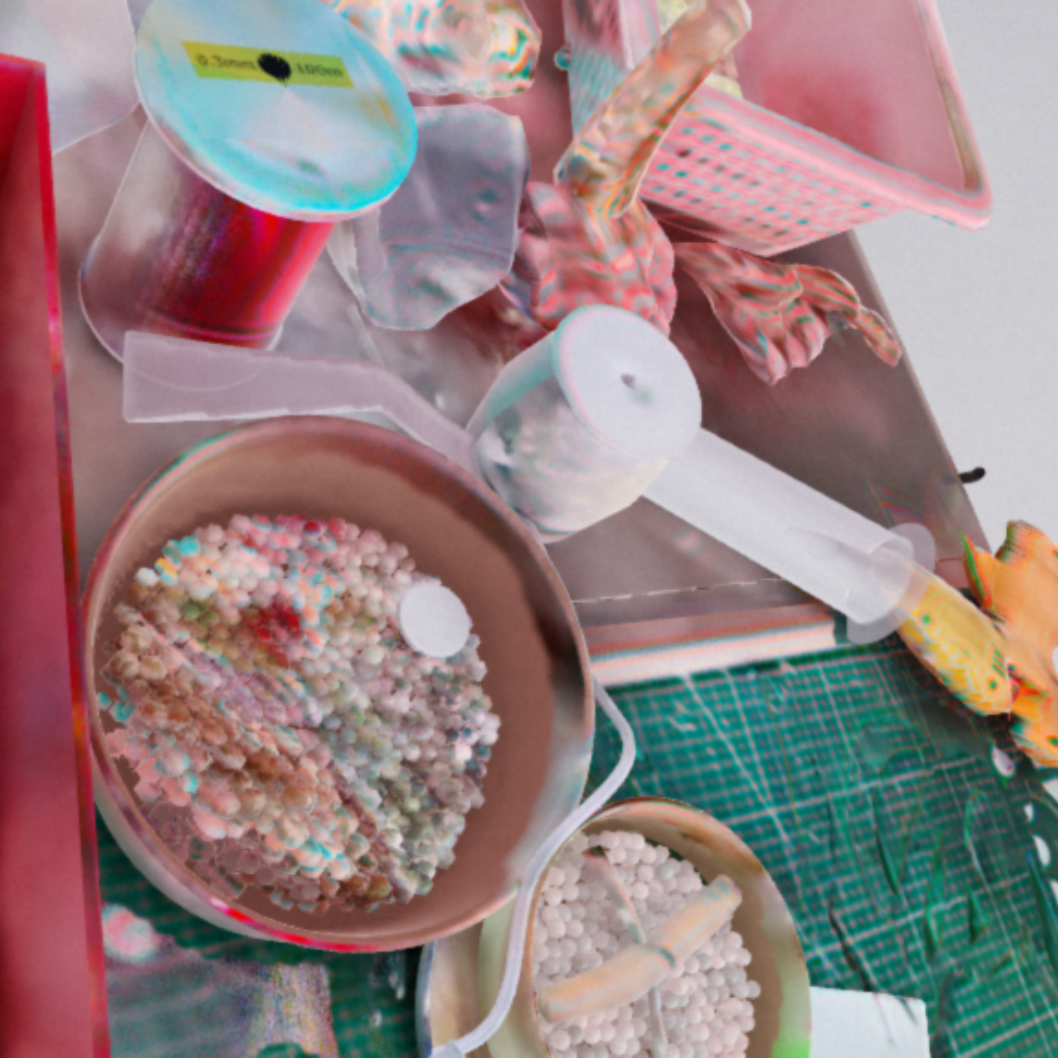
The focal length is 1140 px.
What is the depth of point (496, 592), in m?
0.369
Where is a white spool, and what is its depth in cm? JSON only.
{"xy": [597, 414], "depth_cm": 36.3}
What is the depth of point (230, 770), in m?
0.279
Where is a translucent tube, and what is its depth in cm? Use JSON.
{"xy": [818, 542], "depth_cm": 44.6}
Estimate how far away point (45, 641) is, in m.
0.237
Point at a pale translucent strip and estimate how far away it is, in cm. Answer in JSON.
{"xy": [177, 393], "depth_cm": 33.4}
